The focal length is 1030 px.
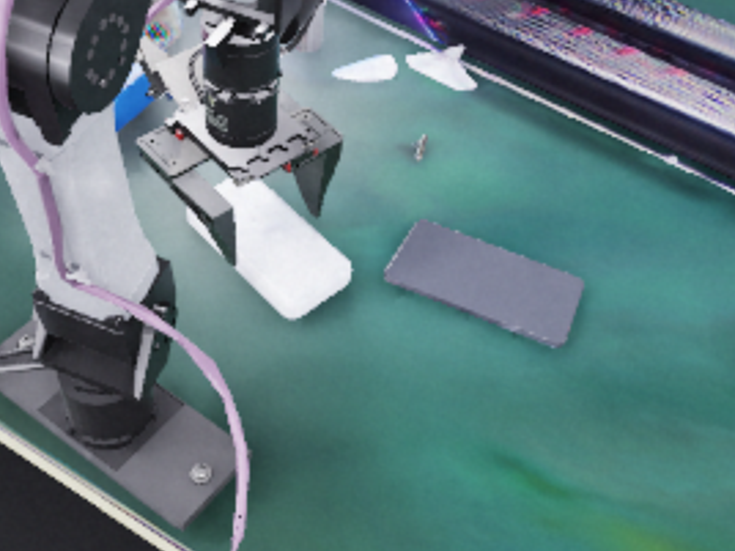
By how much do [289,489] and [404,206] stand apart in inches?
11.96

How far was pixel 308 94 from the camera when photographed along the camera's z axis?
104.2 centimetres

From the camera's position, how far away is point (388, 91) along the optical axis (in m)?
1.055

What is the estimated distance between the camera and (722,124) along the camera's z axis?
0.993m

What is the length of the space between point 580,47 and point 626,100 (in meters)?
0.075

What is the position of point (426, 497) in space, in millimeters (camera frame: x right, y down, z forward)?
(45, 169, 783)

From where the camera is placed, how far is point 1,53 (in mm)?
451

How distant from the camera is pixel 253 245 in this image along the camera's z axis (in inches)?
34.79

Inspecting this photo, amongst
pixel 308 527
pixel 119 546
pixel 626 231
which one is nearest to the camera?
pixel 308 527

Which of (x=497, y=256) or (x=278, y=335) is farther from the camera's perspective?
(x=497, y=256)

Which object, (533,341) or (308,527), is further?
(533,341)

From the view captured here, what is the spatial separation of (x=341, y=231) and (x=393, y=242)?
48 mm

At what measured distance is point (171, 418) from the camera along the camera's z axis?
77.8cm

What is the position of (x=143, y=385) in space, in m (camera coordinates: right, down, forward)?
(-0.150, 0.074, 0.704)

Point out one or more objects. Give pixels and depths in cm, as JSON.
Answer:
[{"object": "dark phone", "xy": [464, 275], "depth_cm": 90.6}, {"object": "long dark strip", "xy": [486, 31], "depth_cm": 106.2}]

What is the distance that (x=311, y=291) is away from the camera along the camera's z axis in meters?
0.860

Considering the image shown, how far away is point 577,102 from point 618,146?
6.6 cm

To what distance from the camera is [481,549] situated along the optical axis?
2.497 ft
